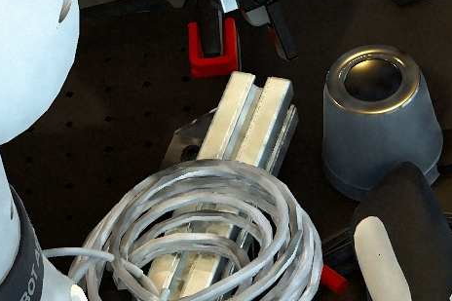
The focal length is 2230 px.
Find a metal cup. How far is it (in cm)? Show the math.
Position in the image: (388, 111)
Edges: (323, 132), (432, 107)
Apparent span = sqrt((432 - 323)**2 + (132 - 107)**2) = 112 px
Real span ~ 6.8 cm
Depth = focal length * real span / apparent span = 2230 * 6.8 / 112 = 135.4 cm
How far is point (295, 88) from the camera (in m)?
1.433
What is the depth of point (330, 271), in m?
1.296
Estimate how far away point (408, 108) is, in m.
1.320
